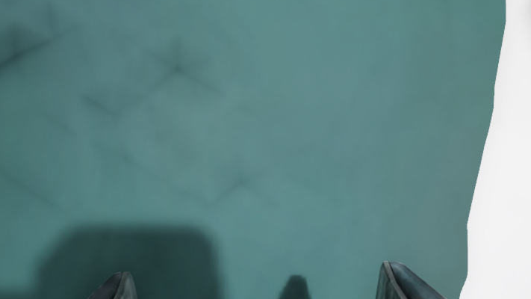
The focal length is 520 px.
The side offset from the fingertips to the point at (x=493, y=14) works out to 7.7cm right.
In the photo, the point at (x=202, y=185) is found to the left of the gripper.
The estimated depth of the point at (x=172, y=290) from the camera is 14.1cm.
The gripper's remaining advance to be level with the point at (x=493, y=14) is 8.8cm.
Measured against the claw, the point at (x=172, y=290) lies left.
